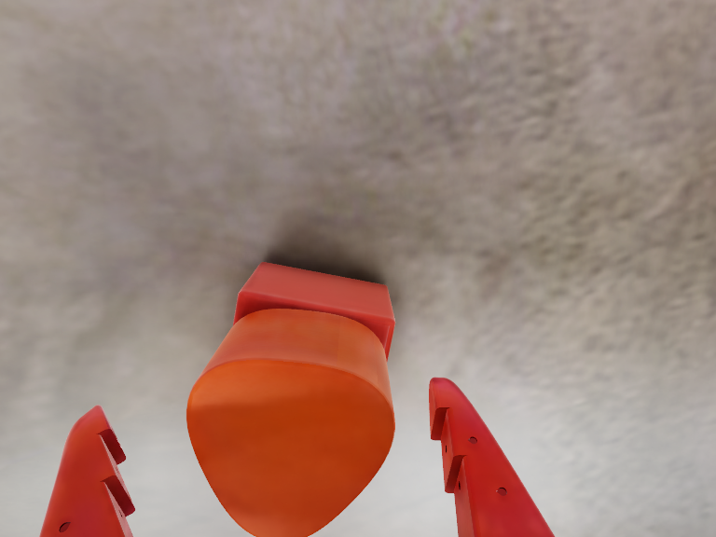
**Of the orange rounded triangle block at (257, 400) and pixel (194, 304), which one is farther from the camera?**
pixel (194, 304)

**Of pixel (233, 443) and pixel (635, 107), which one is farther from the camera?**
pixel (635, 107)

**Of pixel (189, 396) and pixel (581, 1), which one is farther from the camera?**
pixel (581, 1)

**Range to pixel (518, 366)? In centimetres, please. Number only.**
18.9

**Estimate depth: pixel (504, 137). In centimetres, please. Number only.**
17.6

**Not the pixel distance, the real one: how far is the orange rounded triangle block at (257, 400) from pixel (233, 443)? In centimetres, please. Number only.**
0.9

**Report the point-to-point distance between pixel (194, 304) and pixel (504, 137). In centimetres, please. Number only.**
10.2

